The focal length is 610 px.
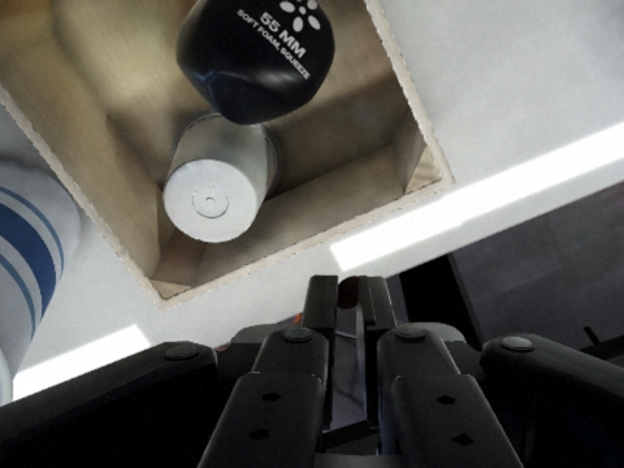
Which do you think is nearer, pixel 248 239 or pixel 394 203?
pixel 394 203

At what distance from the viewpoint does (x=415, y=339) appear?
0.339 ft

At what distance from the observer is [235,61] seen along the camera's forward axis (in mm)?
206

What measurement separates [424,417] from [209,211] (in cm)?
18.5

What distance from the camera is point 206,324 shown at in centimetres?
33.6

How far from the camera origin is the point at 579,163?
0.939 feet

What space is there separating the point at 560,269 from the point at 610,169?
1105 mm

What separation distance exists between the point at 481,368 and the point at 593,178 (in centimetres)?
22.2

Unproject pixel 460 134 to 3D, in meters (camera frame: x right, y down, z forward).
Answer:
(0.070, -0.047, 0.281)

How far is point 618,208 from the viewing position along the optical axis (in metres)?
1.237

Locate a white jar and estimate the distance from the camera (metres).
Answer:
[206, 180], 0.239 metres

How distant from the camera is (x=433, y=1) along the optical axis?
25.4cm

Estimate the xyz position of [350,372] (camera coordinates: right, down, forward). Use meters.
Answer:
(0.093, 0.334, 1.459)

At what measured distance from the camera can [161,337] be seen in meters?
0.341

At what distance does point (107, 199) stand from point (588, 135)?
0.216 metres

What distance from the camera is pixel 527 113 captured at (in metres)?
0.276

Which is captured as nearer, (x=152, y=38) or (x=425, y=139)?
(x=425, y=139)
